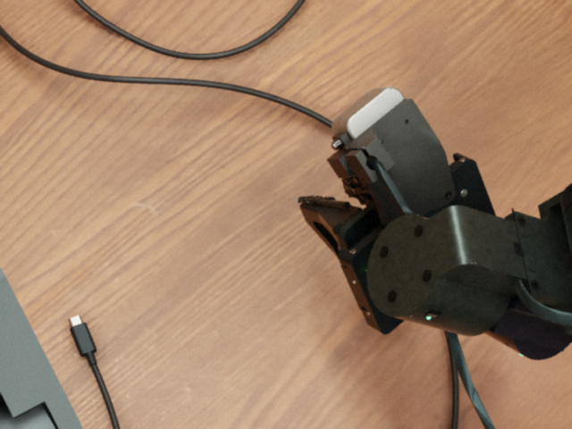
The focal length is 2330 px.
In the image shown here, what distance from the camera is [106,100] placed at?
62.98 inches

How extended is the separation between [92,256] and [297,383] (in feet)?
0.537

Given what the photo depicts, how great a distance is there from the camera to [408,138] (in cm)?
134.3

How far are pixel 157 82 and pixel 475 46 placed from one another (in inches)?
8.94

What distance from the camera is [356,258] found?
1349 millimetres

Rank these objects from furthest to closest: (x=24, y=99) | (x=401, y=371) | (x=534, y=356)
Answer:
(x=24, y=99), (x=401, y=371), (x=534, y=356)

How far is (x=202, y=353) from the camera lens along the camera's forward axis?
1.509m

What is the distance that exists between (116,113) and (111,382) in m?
0.202

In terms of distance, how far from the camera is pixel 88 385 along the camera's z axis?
1499mm

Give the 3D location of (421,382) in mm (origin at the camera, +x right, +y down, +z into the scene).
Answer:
(87, 109, 1499)

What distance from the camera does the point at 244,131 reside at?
158.8cm

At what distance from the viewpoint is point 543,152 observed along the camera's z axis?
1.580 m

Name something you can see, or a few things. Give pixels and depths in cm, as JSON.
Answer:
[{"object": "black charging cable", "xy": [45, 62], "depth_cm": 157.8}, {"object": "small black plug", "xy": [84, 340], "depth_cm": 150.6}]

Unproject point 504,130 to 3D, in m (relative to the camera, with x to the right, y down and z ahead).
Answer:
(0.149, -0.058, 1.588)

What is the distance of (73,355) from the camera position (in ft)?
4.950

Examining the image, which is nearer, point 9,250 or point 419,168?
point 419,168

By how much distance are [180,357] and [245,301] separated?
0.191 feet

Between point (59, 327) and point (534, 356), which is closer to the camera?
point (534, 356)
